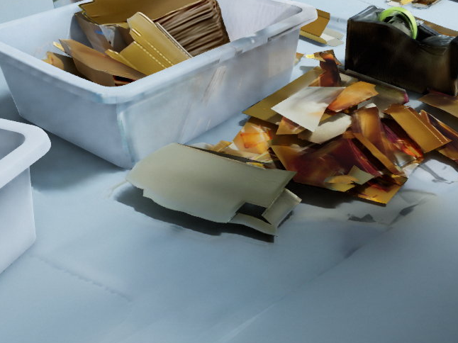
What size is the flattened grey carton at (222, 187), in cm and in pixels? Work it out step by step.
Actual size ≈ 15.4 cm
Edges: (133, 167), (296, 205)
Size in pixels = √((296 − 133)² + (205 − 167)²) = 167 px
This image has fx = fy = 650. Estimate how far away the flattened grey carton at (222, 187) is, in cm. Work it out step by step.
Depth = focal length × actual size / size in pixels = 650 × 15.4 / 167 = 59.9 cm
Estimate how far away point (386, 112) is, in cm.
69.4
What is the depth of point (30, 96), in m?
0.679
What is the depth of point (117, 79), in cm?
63.8
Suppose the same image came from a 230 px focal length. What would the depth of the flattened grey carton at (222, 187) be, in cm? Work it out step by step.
Depth = focal length × actual size / size in pixels = 230 × 15.4 / 167 = 21.2 cm
